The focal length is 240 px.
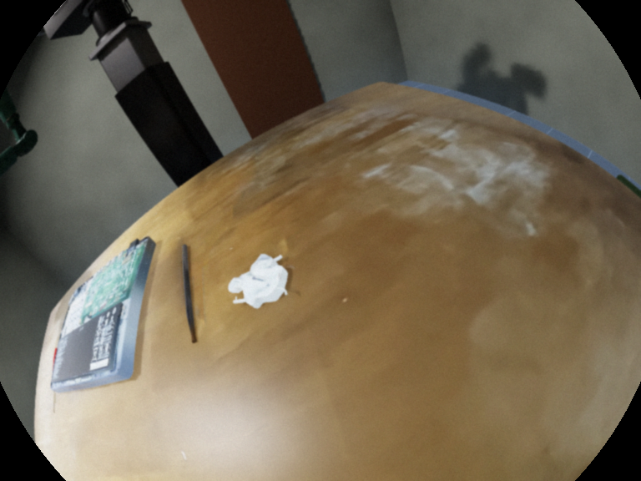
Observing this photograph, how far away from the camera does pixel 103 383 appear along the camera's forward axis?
167mm

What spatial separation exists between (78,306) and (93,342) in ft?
0.58

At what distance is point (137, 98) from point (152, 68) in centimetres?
8.5

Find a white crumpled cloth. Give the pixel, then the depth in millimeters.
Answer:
(270, 288), 185 millimeters

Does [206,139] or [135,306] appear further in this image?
[206,139]

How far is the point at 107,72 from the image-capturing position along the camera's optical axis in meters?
0.33

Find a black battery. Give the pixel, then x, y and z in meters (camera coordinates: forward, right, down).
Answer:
(98, 342), at (0.189, -0.276, 0.127)

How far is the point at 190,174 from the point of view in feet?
2.00

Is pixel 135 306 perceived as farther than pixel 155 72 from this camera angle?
No

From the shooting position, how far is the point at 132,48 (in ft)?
1.04

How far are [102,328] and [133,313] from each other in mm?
63

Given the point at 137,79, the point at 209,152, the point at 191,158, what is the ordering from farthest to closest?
the point at 209,152 → the point at 191,158 → the point at 137,79

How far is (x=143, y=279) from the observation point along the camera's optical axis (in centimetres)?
25.7

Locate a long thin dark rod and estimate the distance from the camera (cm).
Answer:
(185, 256), 25.8 cm

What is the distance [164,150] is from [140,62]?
0.856ft

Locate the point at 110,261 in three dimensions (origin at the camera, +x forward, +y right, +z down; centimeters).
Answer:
(30.1, -35.8, 3.6)

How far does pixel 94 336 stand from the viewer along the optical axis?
0.20 meters

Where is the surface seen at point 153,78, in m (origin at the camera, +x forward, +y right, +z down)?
(0.391, -0.407, -0.394)

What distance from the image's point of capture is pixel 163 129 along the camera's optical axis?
0.49m

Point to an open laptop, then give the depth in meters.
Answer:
(128, 289), 0.232 meters

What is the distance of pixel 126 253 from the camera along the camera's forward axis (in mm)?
293
